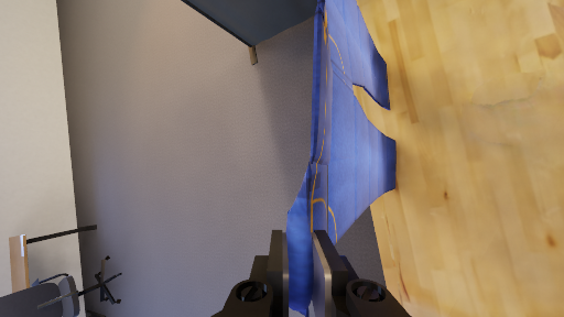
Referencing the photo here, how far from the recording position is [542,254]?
411mm

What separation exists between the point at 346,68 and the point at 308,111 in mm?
1300

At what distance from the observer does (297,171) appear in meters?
1.560

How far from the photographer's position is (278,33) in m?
1.631

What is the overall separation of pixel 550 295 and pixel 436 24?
22.94 inches

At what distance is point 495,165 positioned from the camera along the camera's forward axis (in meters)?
0.444

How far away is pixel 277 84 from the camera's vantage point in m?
1.642

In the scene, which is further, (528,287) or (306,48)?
(306,48)

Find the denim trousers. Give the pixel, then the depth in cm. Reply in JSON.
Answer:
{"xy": [358, 150], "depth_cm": 27.2}

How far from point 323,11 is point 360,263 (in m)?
1.503

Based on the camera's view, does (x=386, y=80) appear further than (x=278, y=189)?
No

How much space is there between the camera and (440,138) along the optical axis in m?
0.489

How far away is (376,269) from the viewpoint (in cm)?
130.3

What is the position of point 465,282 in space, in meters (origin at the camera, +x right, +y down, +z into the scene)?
(0.394, 0.266, 0.469)

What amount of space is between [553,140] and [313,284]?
58.4 centimetres

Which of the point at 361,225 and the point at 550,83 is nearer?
the point at 550,83

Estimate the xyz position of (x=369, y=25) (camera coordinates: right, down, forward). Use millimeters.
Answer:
(225, -342, 562)

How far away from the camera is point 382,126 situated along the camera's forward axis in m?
0.548
